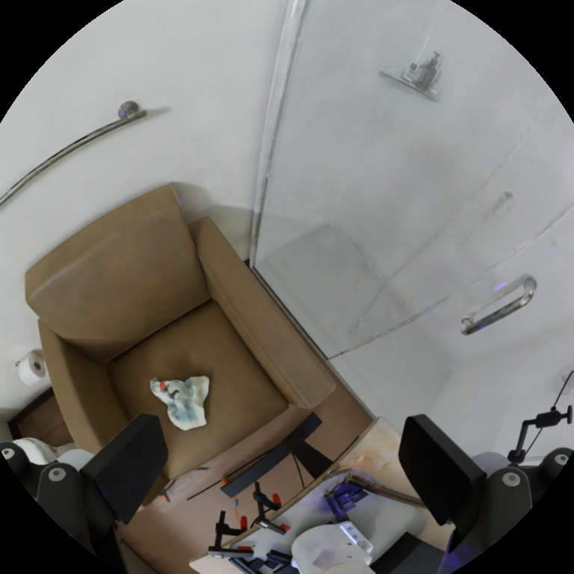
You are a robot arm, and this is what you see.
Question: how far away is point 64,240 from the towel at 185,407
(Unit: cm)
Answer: It's about 63.3 centimetres.

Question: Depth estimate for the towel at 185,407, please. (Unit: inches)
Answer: I'd say 23.1 inches.

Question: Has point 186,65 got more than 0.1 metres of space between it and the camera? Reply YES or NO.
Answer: YES

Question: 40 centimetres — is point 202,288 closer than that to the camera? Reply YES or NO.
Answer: NO

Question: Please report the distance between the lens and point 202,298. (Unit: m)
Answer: Depth: 0.829 metres.

